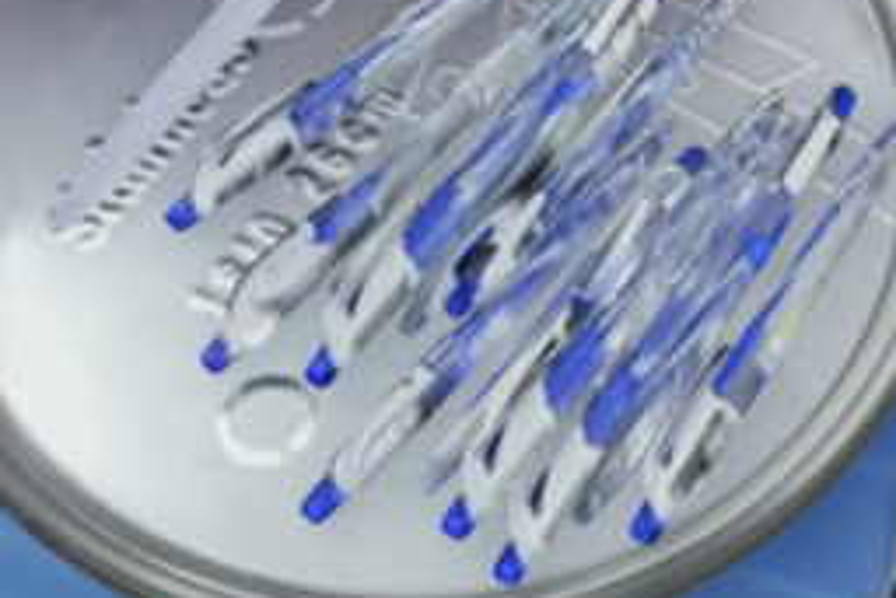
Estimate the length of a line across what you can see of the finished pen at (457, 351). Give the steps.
Actual span: about 12.7 cm
Edges: (308, 518), (671, 114)
Span in pixels = sqrt((671 - 308)^2 + (518 - 114)^2) = 543 px
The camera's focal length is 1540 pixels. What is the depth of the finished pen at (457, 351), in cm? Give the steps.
Distance from the camera = focal length * actual span / span in pixels = 1540 * 12.7 / 543 = 36.0 cm
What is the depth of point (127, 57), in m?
0.38
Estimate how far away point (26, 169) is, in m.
0.37
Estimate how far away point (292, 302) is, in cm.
34.7
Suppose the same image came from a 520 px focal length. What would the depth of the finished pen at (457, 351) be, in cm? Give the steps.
Distance from the camera = focal length * actual span / span in pixels = 520 * 12.7 / 543 = 12.2 cm
